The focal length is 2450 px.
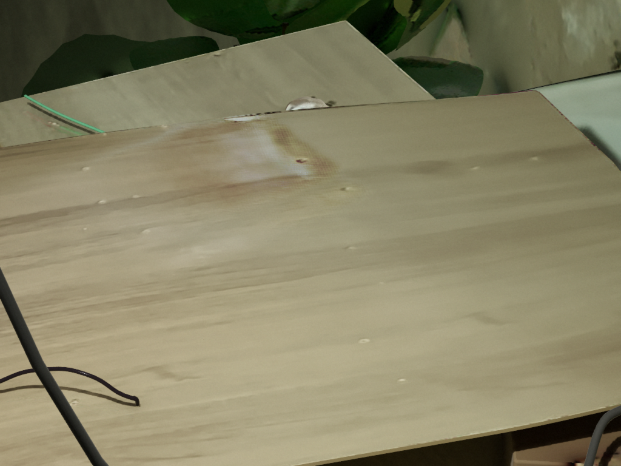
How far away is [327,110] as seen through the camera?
2.06 metres

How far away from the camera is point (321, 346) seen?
1.74 meters

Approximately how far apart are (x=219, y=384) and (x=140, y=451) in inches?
3.85

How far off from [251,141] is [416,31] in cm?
44.1

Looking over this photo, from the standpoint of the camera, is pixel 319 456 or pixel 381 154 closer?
pixel 319 456

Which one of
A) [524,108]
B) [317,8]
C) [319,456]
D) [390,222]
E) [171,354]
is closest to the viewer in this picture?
[319,456]

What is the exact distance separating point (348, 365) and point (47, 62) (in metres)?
1.02

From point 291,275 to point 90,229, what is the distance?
6.46 inches

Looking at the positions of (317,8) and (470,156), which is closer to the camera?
(470,156)

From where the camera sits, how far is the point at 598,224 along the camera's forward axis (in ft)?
6.27

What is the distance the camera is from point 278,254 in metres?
1.85

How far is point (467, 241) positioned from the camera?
6.177ft

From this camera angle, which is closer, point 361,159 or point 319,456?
point 319,456

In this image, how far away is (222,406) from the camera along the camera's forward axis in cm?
167.0

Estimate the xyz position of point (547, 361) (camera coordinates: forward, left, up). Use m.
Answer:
(1.736, -0.168, -0.091)

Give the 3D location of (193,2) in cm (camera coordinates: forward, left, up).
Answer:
(263.7, 12.6, 24.8)

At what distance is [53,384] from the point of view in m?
1.19

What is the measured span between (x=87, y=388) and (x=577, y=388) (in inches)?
13.38

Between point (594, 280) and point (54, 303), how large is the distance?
40.1 centimetres

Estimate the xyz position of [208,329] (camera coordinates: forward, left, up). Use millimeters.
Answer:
(1755, 73, -69)

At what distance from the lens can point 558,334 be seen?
1.77 metres

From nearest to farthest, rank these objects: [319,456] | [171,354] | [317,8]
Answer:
1. [319,456]
2. [171,354]
3. [317,8]

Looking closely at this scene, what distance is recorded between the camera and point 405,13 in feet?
8.03
